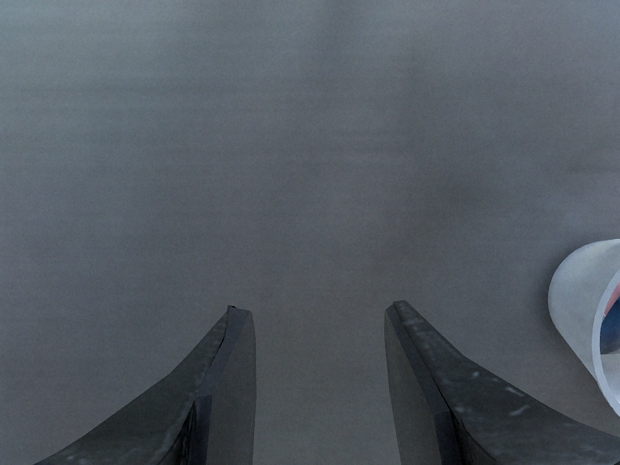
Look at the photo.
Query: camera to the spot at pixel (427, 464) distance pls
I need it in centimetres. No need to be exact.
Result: about 10 cm
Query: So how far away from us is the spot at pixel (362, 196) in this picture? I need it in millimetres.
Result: about 315 mm
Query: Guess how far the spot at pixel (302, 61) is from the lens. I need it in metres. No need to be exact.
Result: about 0.31 m
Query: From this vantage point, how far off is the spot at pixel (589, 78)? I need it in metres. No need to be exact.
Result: about 0.31 m
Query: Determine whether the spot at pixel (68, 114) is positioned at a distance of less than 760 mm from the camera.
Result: yes
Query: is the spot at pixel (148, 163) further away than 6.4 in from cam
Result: yes
